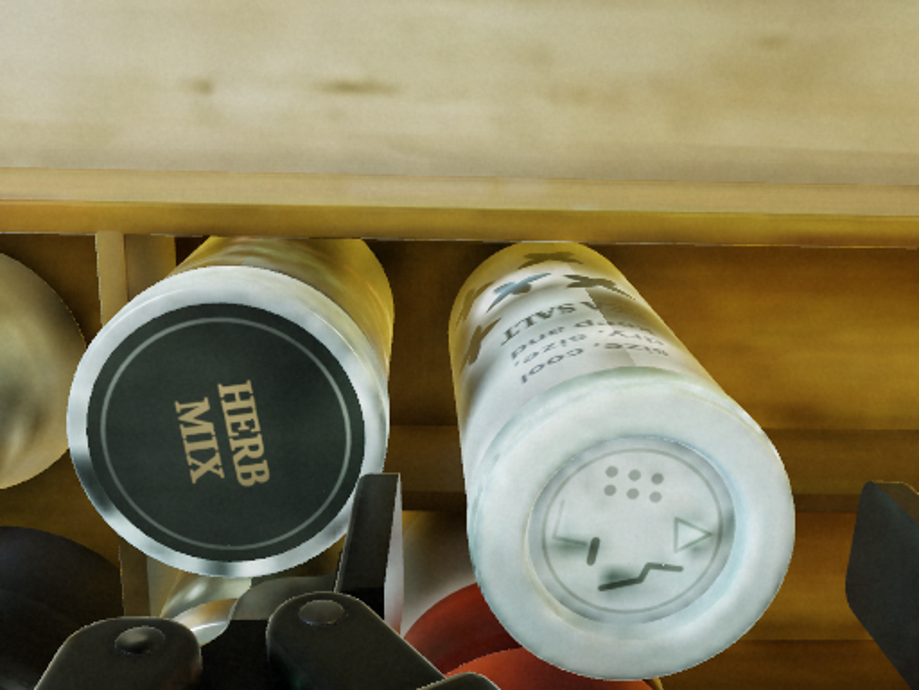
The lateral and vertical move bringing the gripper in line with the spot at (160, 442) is 3.0 inches left and 0.4 inches up.
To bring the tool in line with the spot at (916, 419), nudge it right.
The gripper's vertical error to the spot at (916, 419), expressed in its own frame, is 0.9 inches down.
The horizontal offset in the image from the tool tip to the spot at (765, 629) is 2.4 inches right.
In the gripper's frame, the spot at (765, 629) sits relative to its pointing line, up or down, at 3.4 inches down.
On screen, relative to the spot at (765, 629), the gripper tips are higher.
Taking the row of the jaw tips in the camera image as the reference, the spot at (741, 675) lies below it.
